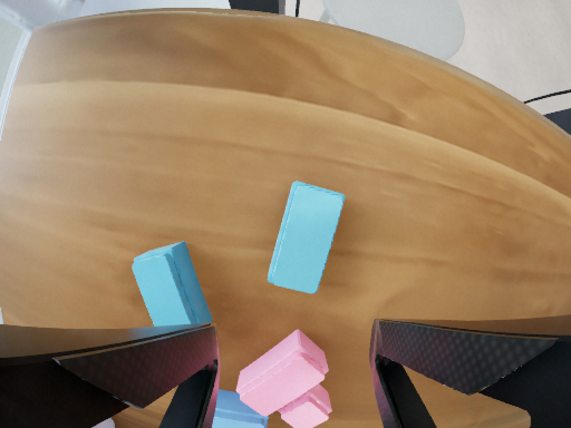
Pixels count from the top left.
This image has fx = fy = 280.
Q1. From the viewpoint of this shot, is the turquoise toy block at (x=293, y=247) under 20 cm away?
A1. Yes.

